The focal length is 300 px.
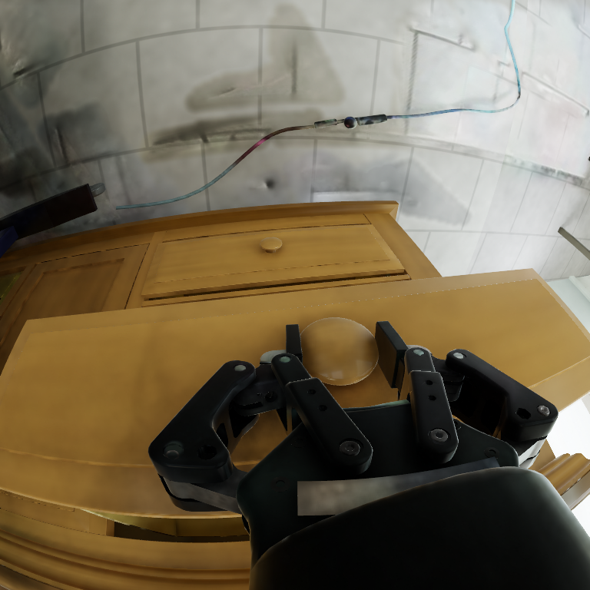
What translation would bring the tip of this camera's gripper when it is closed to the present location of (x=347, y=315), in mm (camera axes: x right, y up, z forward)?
(12, 9, 34)

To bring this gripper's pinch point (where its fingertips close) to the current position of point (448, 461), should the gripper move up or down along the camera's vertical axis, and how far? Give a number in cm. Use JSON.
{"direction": "down", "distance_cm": 2.3}

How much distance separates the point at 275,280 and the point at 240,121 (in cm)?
41.9

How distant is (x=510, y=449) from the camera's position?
66mm

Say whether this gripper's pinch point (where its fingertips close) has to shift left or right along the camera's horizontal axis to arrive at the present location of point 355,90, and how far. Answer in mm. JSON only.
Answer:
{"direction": "right", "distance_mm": 128}

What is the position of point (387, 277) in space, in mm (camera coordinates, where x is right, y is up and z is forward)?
(185, 34, 582)

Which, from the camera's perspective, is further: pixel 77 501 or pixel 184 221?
pixel 184 221

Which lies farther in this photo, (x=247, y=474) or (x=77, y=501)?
(x=77, y=501)

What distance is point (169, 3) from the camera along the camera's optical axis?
0.41m

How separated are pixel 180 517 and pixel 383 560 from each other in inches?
5.27

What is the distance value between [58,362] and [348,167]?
797 millimetres

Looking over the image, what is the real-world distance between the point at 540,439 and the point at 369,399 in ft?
0.31

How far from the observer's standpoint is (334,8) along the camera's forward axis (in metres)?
0.48

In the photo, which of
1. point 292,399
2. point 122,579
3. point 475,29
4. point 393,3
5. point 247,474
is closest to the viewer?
point 247,474

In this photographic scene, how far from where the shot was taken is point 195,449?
74 mm

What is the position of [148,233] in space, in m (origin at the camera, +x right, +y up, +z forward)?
(-0.385, 0.163, 0.718)

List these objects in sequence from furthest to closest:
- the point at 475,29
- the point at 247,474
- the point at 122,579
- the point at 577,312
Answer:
1. the point at 577,312
2. the point at 475,29
3. the point at 122,579
4. the point at 247,474

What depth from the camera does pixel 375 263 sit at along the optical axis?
1.975 feet

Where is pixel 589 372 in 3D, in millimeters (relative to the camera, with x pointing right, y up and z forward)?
(244, -64, 159)

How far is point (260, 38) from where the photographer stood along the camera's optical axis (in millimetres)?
515

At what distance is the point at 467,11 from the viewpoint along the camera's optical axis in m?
0.47

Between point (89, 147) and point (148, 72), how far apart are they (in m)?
0.25

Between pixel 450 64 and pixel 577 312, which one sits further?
pixel 577 312

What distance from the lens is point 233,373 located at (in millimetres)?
111

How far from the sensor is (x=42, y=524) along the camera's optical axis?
206mm

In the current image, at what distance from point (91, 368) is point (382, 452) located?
0.600 feet

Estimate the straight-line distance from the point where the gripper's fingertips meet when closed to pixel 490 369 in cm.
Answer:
8.8
